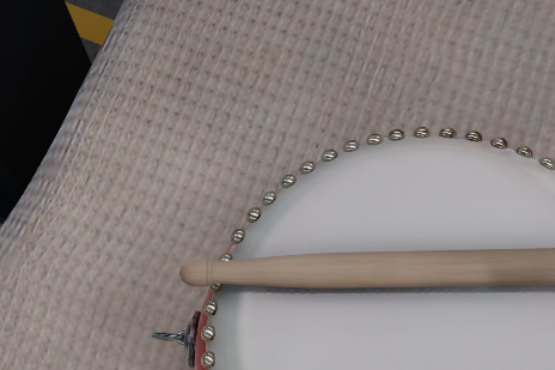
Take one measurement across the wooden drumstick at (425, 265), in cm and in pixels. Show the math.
True size: about 1.7 cm
Endpoints: (425, 250), (425, 285)
Apparent size = 285 - 250 = 35 px
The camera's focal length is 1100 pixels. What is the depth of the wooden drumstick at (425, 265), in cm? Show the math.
Distance from the camera = focal length * true size / apparent size = 1100 * 1.7 / 35 = 53.4 cm
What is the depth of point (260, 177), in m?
0.692
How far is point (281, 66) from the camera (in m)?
0.717
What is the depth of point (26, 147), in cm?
97.0
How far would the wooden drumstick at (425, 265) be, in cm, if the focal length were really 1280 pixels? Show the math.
Distance from the camera = focal length * true size / apparent size = 1280 * 1.7 / 35 = 62.2 cm
